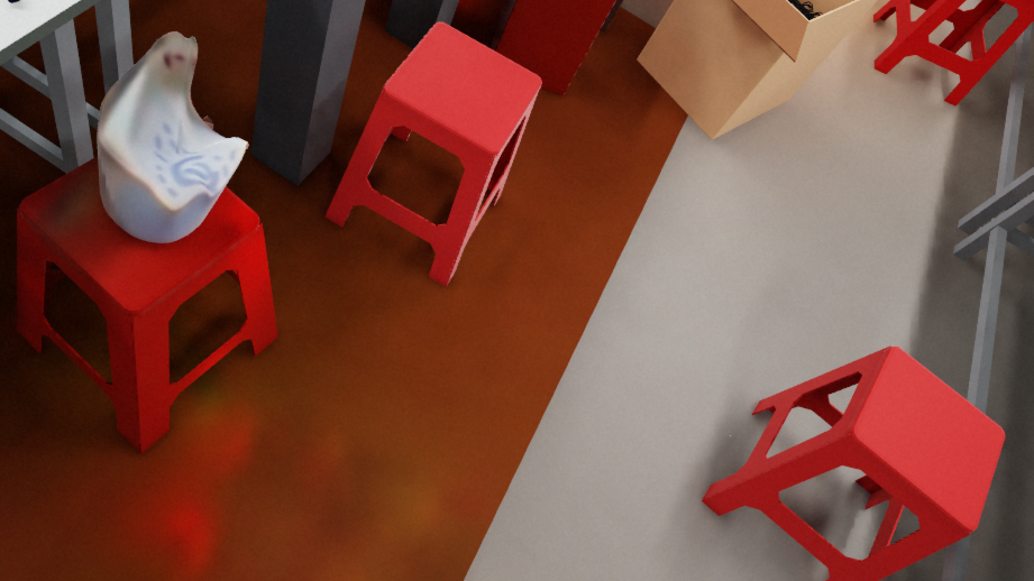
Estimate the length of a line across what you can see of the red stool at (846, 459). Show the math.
Physical size ≈ 49.6 cm
Edge pixels: (772, 396), (946, 546)
Size in the image = √((946 − 772)² + (546 − 396)²) = 230 px
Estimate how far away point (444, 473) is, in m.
1.693
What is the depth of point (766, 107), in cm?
258.9
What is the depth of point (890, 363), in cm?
159.9
